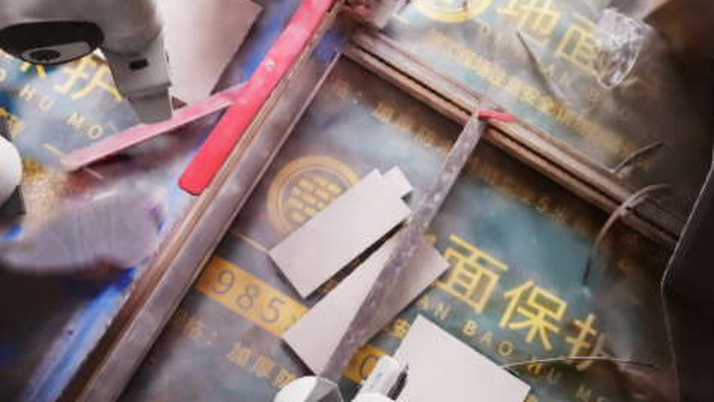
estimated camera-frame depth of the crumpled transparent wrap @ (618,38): 1.5 m
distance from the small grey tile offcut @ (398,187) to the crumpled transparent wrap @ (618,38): 0.5 m
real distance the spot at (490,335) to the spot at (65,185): 0.8 m
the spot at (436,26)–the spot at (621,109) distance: 0.4 m
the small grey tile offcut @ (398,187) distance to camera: 1.4 m
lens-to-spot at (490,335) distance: 1.4 m
